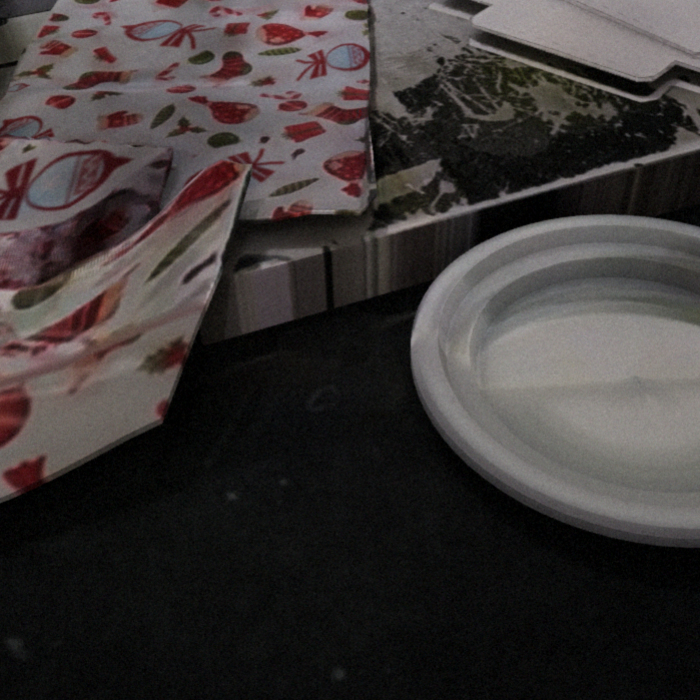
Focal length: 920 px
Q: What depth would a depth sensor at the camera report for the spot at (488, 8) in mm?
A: Looks like 470 mm.
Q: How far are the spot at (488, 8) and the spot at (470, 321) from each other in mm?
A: My estimate is 217 mm.
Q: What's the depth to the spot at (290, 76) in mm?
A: Maybe 431 mm.
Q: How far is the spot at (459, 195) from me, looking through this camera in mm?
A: I'd say 363 mm.
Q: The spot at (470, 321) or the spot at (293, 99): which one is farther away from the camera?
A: I'd go with the spot at (293, 99).
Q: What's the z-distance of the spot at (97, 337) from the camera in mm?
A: Depth: 299 mm.
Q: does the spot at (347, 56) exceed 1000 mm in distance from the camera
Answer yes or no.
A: No
